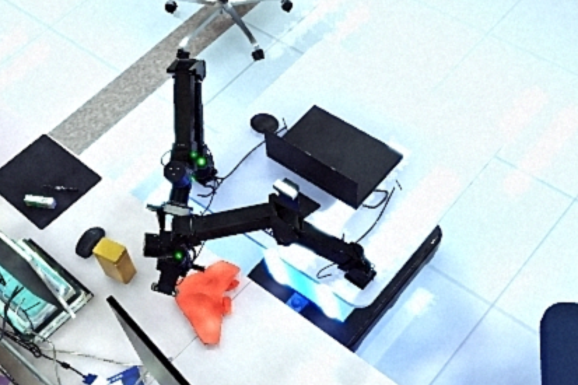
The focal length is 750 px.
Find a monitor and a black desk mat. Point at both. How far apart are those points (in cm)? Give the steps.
Monitor: at (48, 284), depth: about 175.0 cm
Black desk mat: at (62, 164), depth: about 241.0 cm
Difference in the image plane: about 39.2 cm
Depth difference = 241.0 - 175.0 = 66.0 cm
Straight-line distance = sqrt(difference in the image plane^2 + depth difference^2) = sqrt(39.2^2 + 66.0^2) = 76.8 cm
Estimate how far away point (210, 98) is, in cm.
353.7
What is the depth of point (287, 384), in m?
1.955
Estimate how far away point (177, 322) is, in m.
2.077
